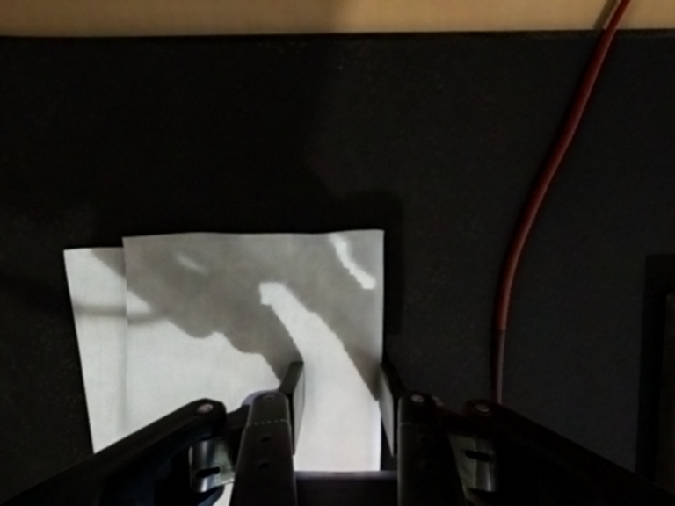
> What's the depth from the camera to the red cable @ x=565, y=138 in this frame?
about 12.5 cm
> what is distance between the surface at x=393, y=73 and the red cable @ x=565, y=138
about 8.0 cm
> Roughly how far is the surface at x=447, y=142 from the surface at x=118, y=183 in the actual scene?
about 15.2 cm
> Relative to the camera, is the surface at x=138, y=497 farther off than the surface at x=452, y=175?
no
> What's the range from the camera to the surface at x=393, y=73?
about 12.8 cm
